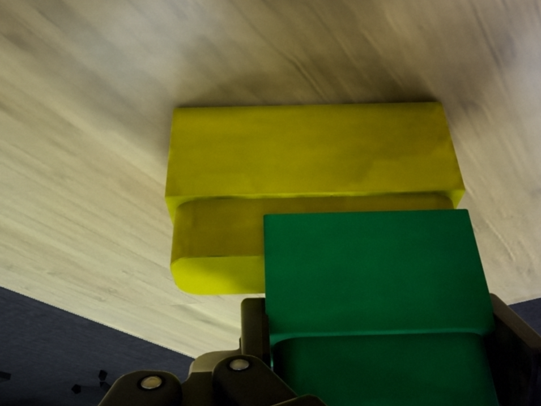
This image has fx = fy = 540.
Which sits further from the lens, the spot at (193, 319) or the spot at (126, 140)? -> The spot at (193, 319).
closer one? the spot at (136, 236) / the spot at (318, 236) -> The spot at (318, 236).
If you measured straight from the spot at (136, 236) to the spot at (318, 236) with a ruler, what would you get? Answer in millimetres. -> ~132 mm.
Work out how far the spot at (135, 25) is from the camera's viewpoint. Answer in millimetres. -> ~161 mm.
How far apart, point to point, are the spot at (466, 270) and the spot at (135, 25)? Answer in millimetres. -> ~121 mm.
